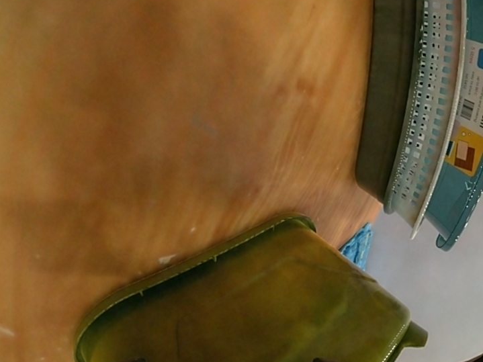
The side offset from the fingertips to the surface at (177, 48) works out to 1.0 inches left.
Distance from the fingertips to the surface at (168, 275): 3.0 inches.
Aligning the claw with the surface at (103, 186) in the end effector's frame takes 2.6 inches left and 3.0 inches up.
